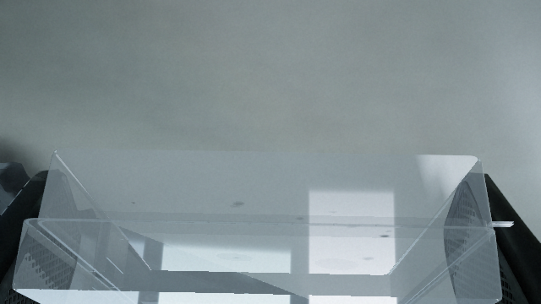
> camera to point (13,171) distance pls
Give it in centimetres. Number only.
24.8
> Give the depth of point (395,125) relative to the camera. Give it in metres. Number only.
0.233
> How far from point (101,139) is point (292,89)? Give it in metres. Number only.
0.090
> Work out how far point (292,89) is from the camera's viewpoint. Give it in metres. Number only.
0.212
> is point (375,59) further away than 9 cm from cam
yes
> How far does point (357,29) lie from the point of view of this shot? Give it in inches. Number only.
7.1
